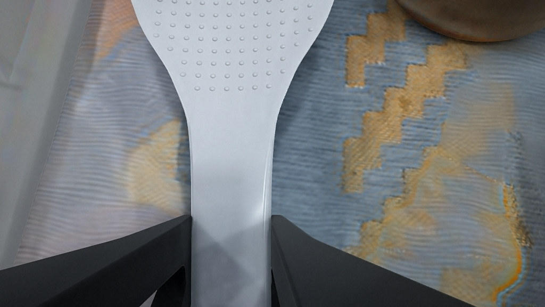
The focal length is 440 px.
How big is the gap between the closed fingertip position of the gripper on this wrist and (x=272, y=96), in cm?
3.8

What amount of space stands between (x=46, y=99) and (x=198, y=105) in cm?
12.6

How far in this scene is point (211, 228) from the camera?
4.21 inches

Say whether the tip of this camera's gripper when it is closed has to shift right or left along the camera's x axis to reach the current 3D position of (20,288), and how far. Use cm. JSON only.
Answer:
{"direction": "left", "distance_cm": 1.8}

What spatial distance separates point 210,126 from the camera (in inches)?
4.53

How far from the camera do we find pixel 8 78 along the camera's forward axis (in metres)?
0.191

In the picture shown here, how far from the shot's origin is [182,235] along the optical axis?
9.8 cm

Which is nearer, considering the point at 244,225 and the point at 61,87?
the point at 244,225

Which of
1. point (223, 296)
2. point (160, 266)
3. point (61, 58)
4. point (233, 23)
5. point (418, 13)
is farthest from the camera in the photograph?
point (61, 58)

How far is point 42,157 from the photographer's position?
0.675 feet

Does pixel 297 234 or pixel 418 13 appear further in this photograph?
pixel 418 13

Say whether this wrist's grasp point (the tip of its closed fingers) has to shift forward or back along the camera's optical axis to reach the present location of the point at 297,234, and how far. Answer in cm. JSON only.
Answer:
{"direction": "back", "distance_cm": 3.2}

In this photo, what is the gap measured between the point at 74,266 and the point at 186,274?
45 millimetres

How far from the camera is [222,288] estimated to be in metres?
0.105

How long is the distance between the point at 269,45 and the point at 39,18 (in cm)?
13.8

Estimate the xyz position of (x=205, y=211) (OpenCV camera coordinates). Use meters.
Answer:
(-0.017, 0.014, 0.108)

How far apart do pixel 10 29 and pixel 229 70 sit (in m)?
0.128

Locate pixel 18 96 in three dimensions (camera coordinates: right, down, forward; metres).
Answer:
(-0.112, -0.025, 0.195)

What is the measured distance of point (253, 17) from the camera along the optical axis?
0.126m

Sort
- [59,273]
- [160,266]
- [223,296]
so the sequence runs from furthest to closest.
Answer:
1. [223,296]
2. [160,266]
3. [59,273]

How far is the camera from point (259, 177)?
10.9cm

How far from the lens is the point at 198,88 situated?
118mm

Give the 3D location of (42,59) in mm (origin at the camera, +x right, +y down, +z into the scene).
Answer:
(-107, -44, 206)

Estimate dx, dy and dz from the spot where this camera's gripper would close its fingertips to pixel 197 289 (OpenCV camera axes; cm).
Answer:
(-0.8, 1.1, -1.0)

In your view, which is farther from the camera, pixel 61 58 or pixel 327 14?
pixel 61 58
